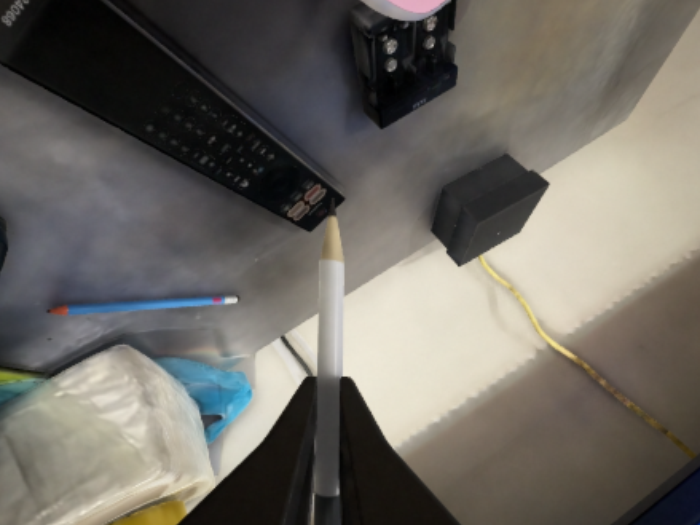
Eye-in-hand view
- sensor-to-black tv remote at x=83, y=51 distance (centimeters): 15
- sensor-to-blue pencil at x=180, y=302 distance (centimeters): 33
- sensor-to-spot at x=257, y=177 distance (centimeters): 25
